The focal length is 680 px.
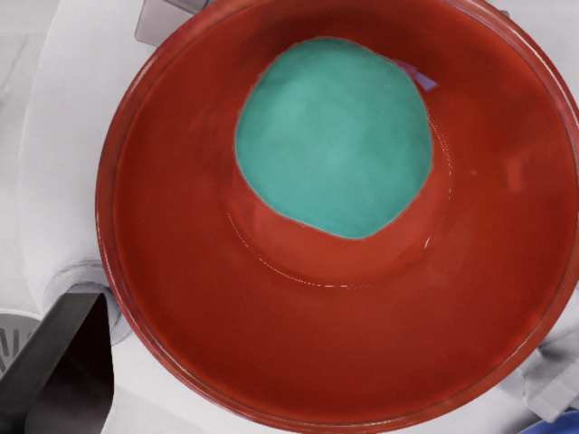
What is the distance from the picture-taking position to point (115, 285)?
0.734 feet

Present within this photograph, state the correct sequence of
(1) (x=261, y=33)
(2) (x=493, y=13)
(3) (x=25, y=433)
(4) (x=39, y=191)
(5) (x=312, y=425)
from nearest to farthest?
(3) (x=25, y=433) → (2) (x=493, y=13) → (1) (x=261, y=33) → (5) (x=312, y=425) → (4) (x=39, y=191)

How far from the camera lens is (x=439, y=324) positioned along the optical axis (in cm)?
26.0

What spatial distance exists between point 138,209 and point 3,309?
64.9 cm

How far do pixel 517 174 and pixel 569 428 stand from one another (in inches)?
5.60

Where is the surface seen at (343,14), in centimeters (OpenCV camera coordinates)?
(1.7, -6.5, 21.9)

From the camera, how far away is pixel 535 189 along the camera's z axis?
233 millimetres

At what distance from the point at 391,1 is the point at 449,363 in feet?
0.424

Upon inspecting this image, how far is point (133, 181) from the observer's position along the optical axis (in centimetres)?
22.5

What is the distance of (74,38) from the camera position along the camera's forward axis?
0.274m

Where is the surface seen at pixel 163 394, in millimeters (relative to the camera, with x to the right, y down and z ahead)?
(-62, 87, 331)

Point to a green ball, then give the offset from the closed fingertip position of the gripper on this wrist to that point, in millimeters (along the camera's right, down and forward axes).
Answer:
(316, 102), offset (-4, -50, 67)

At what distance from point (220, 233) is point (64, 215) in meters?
0.080

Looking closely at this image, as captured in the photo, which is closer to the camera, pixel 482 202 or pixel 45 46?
pixel 482 202

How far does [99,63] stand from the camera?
0.278 meters

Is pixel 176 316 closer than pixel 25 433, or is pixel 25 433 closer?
pixel 25 433

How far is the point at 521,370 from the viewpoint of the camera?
31.2 centimetres

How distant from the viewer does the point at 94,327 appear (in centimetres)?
10.9
